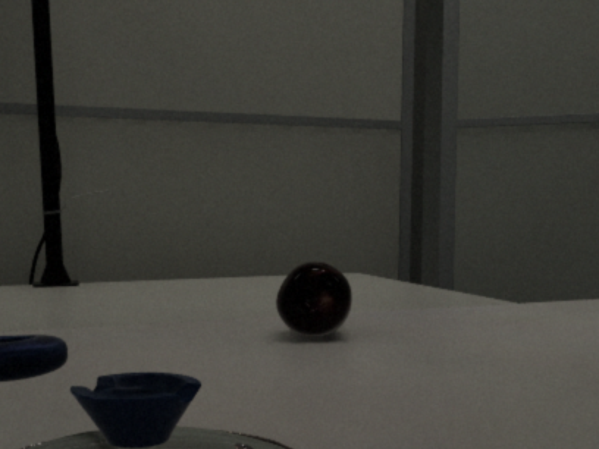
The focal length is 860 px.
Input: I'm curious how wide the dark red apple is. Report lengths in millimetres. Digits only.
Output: 76
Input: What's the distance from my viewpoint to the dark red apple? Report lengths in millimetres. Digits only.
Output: 862
